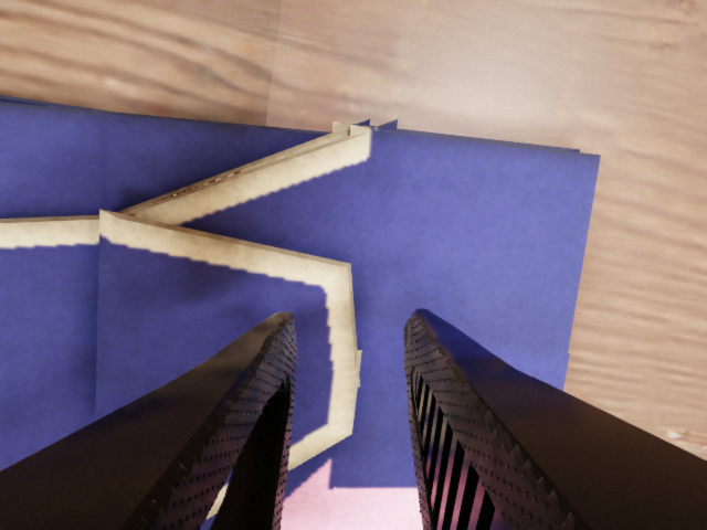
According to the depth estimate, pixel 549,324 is 141 millimeters from the camera.
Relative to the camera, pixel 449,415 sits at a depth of 58 millimeters.
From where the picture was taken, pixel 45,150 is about 120 millimeters away.
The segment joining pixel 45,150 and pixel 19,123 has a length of 10 millimeters.
